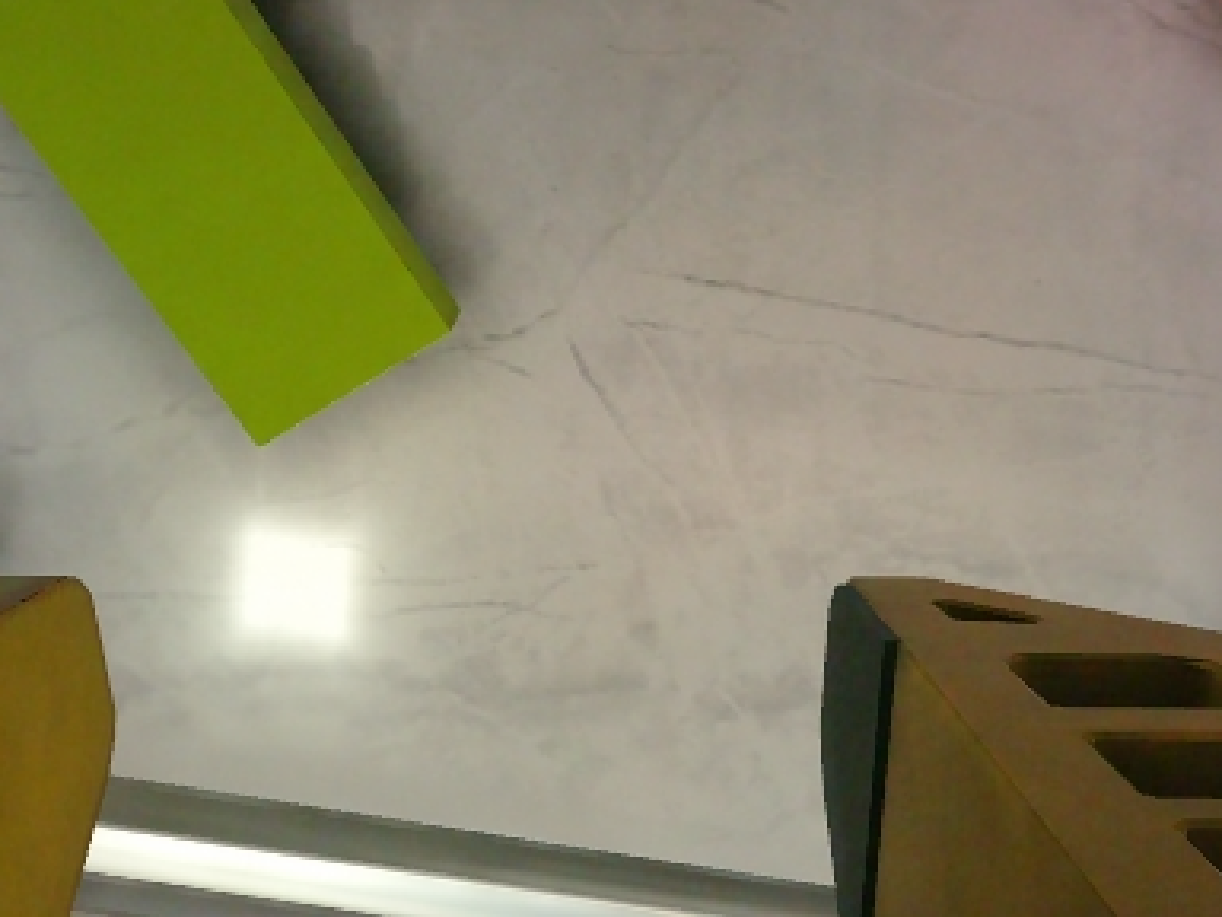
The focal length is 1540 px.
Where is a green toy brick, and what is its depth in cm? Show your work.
Location: (345, 300)
Edges: (109, 248), (314, 94)
Apparent size = √((314 - 109)² + (248 - 94)²) = 256 px
Actual size ≈ 3.3 cm
Depth = focal length · actual size / apparent size = 1540 · 3.3 / 256 = 19.9 cm
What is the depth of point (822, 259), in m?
0.209
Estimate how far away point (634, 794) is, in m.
0.242
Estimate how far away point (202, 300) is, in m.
0.200
